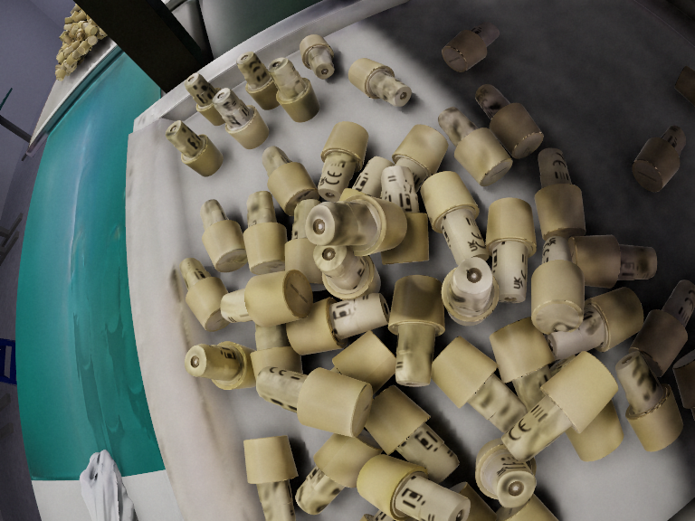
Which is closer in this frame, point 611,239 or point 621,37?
point 611,239

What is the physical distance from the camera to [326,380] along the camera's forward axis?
0.348 feet

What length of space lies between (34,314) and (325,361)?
347mm

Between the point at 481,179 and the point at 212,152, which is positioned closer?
the point at 481,179

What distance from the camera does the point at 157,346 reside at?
14.2cm

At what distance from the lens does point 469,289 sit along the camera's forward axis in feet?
0.325

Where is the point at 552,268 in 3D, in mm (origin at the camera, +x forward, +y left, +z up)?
(106, -72, -3)

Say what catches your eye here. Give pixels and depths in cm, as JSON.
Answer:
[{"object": "beige component", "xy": [413, 318], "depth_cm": 11.7}]

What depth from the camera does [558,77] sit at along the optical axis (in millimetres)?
157

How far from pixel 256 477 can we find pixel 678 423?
6.48 inches

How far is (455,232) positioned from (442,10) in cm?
19.3

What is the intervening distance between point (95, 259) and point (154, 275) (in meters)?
0.134

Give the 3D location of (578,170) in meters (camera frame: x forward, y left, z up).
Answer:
(0.137, -0.112, 0.044)

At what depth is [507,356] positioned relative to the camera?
0.107m

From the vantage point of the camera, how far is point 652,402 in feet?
0.273

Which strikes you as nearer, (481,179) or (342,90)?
(481,179)

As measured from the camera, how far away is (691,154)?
117 millimetres

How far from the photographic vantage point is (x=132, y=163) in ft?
0.640
